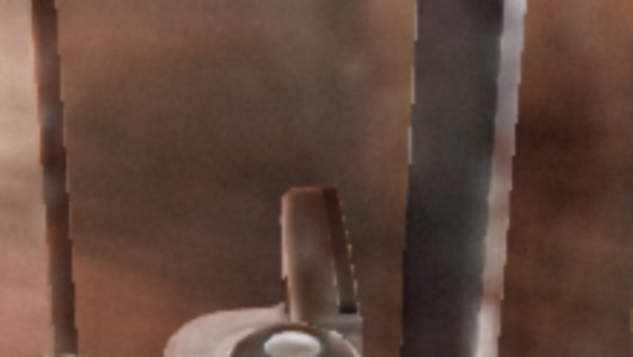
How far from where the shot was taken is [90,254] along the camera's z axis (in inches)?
8.93

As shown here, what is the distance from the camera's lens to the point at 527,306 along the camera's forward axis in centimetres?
19.5

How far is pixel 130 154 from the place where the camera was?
216mm

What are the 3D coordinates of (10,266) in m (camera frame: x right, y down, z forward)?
(-0.052, 0.015, 0.236)

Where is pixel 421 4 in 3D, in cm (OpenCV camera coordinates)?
(1.1, -1.9, 15.0)

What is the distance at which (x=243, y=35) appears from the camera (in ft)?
0.656

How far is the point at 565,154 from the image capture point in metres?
0.185

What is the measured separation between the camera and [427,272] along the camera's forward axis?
16.1 centimetres

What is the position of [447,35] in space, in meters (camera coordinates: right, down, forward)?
(0.014, -0.015, 0.150)

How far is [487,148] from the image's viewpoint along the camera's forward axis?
0.501 ft

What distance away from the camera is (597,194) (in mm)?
185

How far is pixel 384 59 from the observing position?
192 mm
